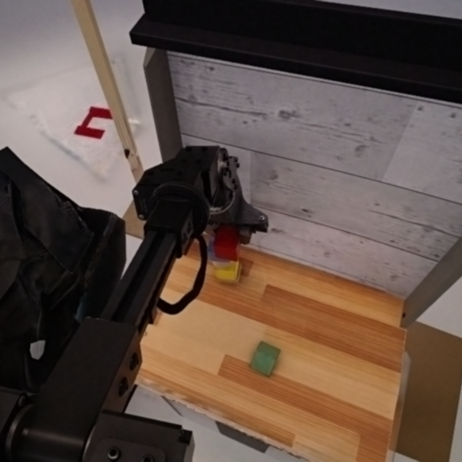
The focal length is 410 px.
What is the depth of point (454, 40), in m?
0.28
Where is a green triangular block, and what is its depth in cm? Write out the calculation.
Position in the image: (262, 360)
Edge pixels: (259, 372), (270, 344)
Size in pixels = √((270 − 259)² + (372 − 344)²) = 30 px
Real size ≈ 4.0 cm
Distance = focal length × real size ÷ size in pixels = 410 × 4.0 ÷ 30 = 54.7 cm
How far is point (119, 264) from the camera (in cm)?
97.4
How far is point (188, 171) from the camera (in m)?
0.32
